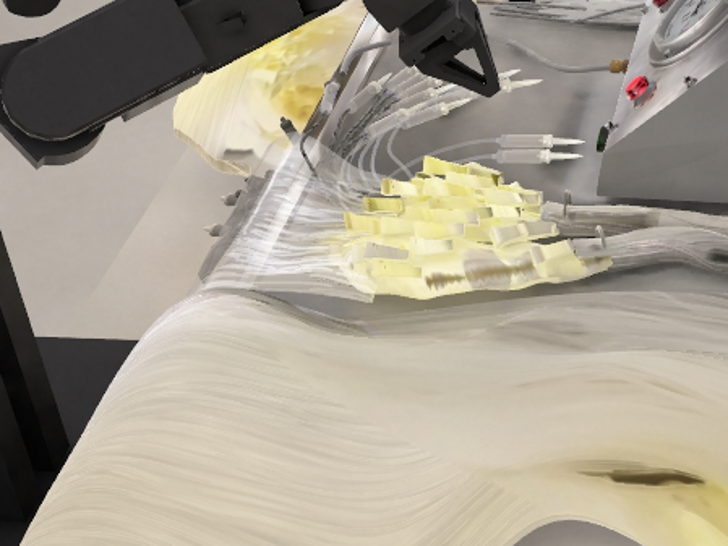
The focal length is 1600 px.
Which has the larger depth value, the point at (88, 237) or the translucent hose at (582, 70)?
point at (88, 237)
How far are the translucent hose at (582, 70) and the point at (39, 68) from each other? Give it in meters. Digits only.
0.52
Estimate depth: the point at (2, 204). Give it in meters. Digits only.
3.14
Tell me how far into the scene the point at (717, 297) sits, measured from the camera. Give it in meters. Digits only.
1.25
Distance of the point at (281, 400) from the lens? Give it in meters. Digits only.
1.18
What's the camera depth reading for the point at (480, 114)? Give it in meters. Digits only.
1.55
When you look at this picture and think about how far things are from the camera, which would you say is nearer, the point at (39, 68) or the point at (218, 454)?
point at (218, 454)
